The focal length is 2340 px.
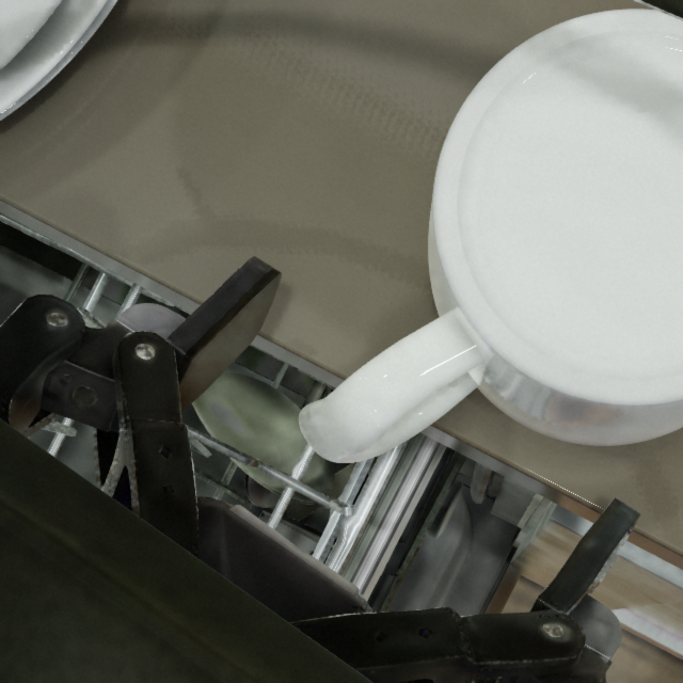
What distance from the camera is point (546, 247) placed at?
0.476 m

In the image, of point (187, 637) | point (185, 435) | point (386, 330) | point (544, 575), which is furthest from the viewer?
point (544, 575)

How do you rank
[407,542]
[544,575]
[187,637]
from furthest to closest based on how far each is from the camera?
[544,575] → [407,542] → [187,637]

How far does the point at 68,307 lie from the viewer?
47.5 cm

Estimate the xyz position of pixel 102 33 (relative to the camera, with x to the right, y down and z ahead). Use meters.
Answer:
(-0.060, -0.077, 0.583)

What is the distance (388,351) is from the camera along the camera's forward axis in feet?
1.587

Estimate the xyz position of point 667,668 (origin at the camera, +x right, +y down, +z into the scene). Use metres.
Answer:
(0.203, 0.204, 1.458)

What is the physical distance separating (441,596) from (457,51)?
72.0 centimetres

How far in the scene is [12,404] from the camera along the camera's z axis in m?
0.457

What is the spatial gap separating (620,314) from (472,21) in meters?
0.131

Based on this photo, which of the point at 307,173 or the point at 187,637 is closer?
the point at 187,637

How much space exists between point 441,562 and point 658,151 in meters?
0.796

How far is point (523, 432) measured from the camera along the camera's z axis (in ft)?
1.857

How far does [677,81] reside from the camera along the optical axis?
1.573 feet

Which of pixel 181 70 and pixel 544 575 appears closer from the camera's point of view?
pixel 181 70

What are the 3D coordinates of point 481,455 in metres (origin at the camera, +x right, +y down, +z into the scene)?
(0.035, 0.028, 0.575)

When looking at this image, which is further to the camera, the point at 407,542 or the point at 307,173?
the point at 407,542

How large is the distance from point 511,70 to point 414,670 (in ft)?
0.414

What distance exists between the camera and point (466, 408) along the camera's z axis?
0.567 meters

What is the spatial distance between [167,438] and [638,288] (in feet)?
0.331

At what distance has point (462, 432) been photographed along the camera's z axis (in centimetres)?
56.7

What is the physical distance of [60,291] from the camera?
129.8 centimetres

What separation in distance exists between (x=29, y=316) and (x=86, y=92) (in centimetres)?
12.5
